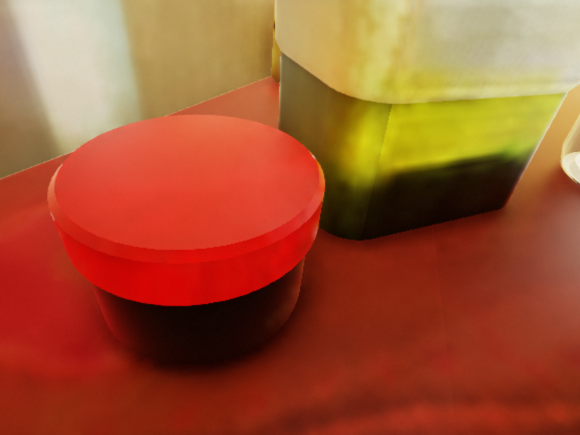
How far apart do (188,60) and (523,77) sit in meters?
0.152

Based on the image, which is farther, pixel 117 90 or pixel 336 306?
pixel 117 90

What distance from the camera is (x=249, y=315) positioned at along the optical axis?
75 mm

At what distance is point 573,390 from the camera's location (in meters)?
0.085

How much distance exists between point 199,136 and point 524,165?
11.8 centimetres

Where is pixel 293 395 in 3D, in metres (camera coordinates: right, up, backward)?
(0.001, -0.039, -0.080)

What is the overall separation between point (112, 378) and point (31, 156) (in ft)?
0.342

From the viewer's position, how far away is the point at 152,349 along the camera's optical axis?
0.077 meters

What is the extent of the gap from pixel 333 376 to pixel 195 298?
4.0cm

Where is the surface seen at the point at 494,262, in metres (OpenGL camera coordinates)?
(0.069, -0.015, -0.119)

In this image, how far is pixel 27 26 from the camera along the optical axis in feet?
0.408

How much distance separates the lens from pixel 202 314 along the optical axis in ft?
0.229

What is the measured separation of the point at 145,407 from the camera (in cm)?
7.5

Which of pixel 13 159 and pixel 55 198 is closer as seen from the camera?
pixel 55 198

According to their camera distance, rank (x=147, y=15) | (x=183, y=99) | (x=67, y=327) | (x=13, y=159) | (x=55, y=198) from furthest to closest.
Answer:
(x=183, y=99)
(x=147, y=15)
(x=13, y=159)
(x=67, y=327)
(x=55, y=198)

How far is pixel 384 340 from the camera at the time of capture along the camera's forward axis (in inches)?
3.63

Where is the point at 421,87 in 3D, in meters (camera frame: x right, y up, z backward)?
(0.033, 0.033, -0.091)

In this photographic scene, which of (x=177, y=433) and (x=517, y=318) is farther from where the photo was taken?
(x=517, y=318)

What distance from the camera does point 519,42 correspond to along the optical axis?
95mm

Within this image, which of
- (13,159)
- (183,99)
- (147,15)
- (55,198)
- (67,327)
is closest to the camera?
(55,198)

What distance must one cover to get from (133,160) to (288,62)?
0.216 ft

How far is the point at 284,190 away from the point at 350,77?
0.124 ft

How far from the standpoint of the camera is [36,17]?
125mm
